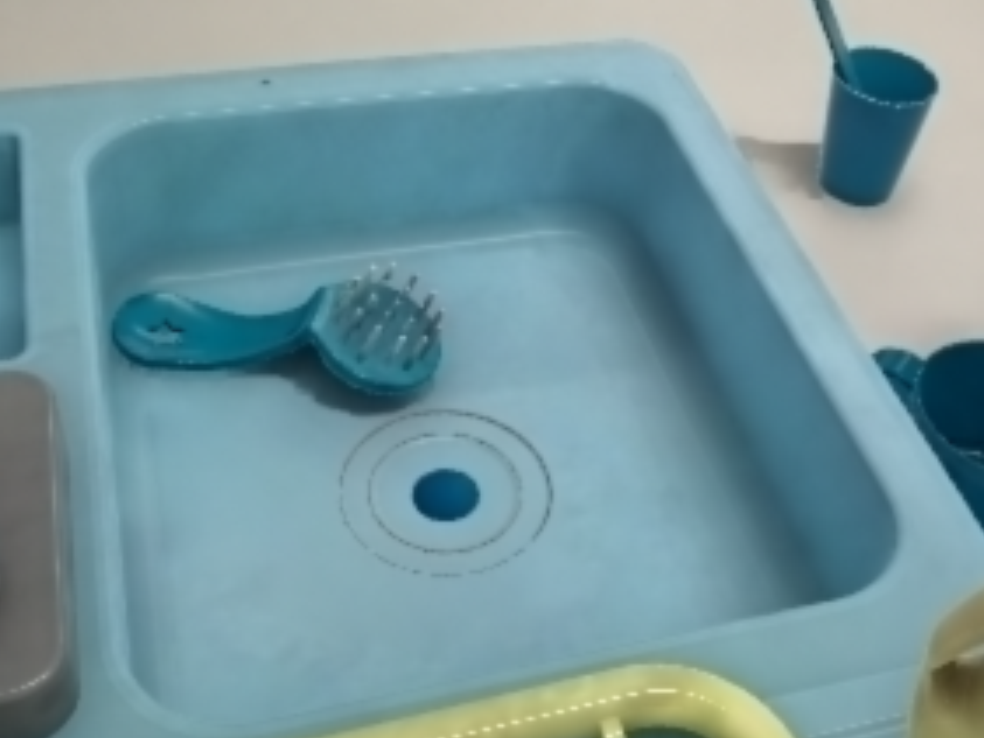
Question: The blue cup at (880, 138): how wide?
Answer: 0.036 m.

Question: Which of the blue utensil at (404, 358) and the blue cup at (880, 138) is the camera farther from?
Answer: The blue cup.

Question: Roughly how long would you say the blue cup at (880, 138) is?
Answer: 0.063 m.

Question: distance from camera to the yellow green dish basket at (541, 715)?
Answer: 0.270 m.

